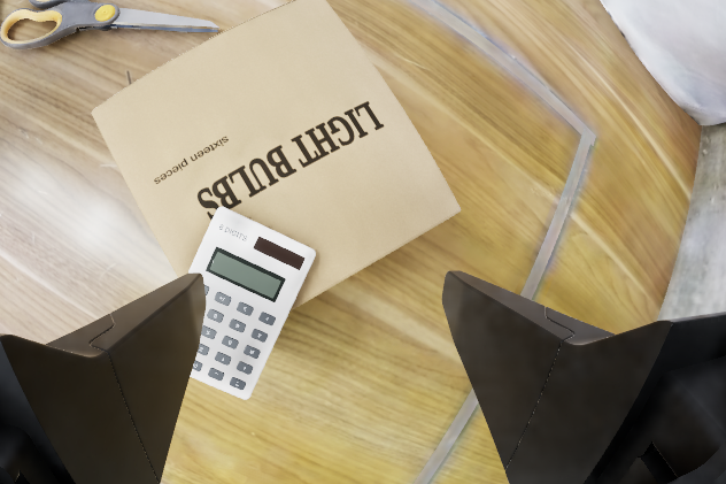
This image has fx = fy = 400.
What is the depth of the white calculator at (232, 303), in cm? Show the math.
Actual size ~ 8.6 cm
Opposite edges: (197, 380), (268, 227)
Size in pixels = sqrt((268 - 197)**2 + (380 - 227)**2) = 169 px
Distance = focal length * actual size / size in pixels = 400 * 8.6 / 169 = 20.4 cm
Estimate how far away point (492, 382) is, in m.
0.09
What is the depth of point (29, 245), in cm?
25.6
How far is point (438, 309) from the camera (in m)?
0.32
